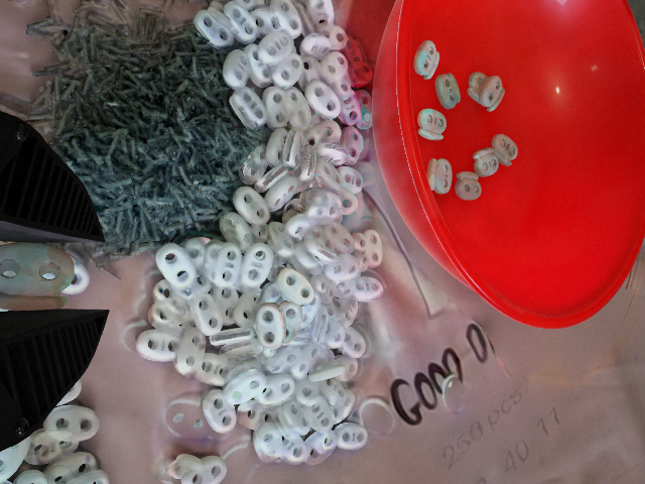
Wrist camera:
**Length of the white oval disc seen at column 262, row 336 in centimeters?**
2.3

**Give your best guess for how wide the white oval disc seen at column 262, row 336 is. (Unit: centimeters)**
1.5

